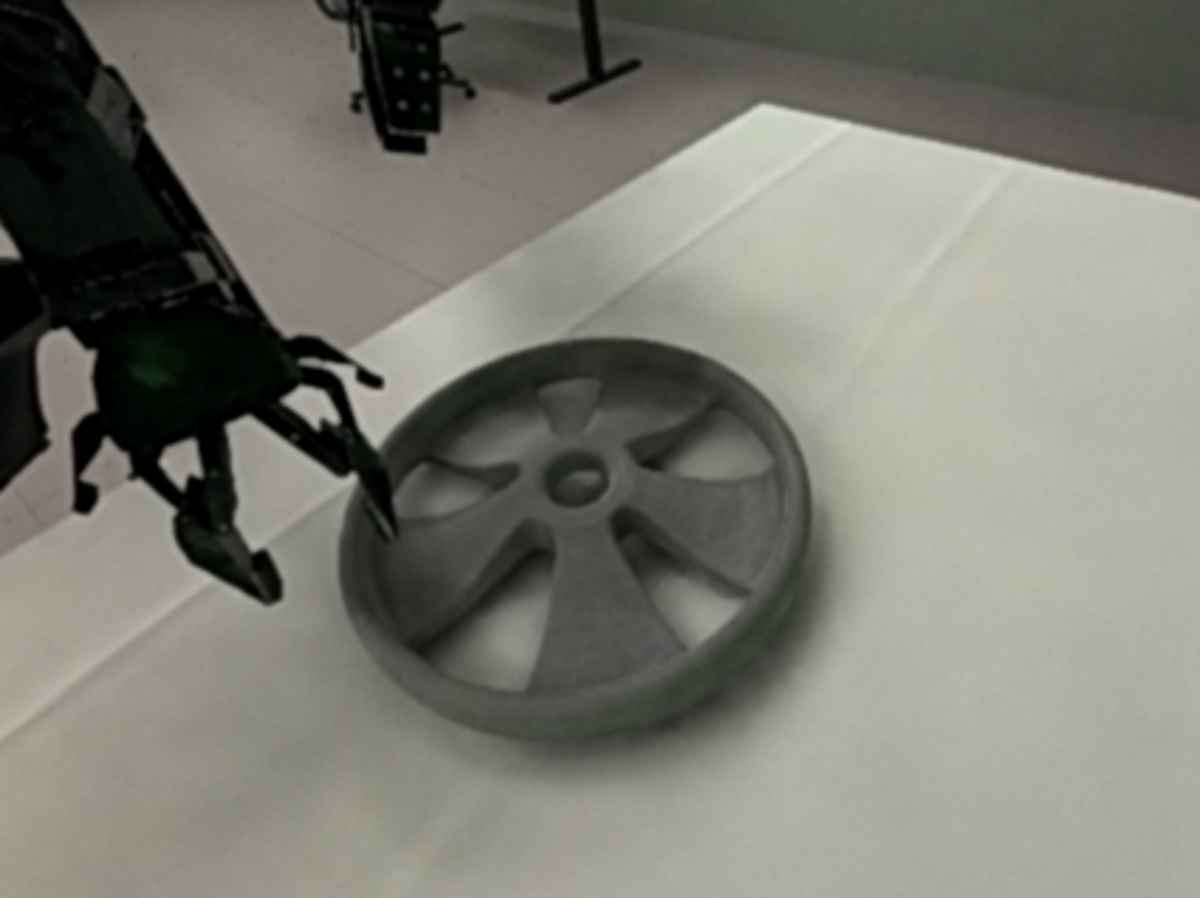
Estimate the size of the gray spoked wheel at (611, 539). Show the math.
Actual span ≈ 27.6 cm
Endpoints: (339, 539), (809, 539)
Apparent span = 809 − 339 = 470 px
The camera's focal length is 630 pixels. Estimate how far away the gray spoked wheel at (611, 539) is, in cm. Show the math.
Depth = focal length × actual span / apparent span = 630 × 27.6 / 470 = 37.0 cm
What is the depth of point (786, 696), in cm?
34.5
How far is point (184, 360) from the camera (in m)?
0.254
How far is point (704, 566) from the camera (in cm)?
38.5
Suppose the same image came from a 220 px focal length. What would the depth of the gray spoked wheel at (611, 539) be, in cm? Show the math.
Depth = focal length × actual span / apparent span = 220 × 27.6 / 470 = 12.9 cm
